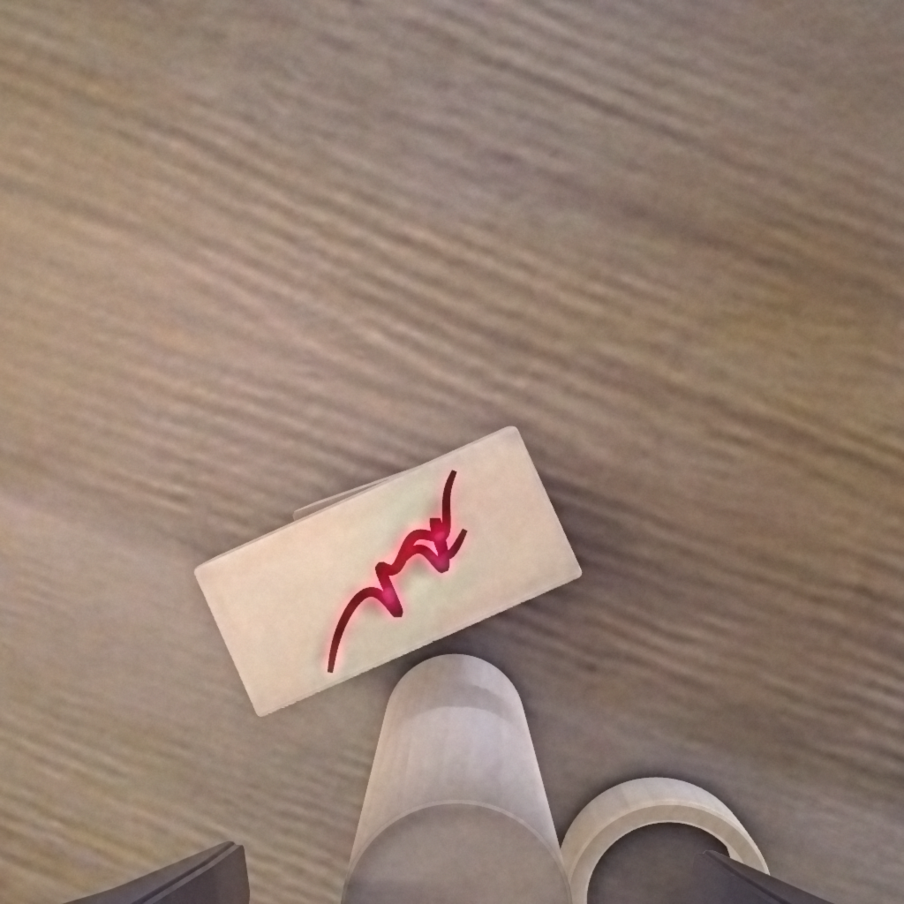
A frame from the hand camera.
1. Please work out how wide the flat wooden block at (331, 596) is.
2.8 centimeters.
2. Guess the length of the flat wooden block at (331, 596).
6.0 centimeters.
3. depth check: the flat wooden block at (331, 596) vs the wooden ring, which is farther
The wooden ring.
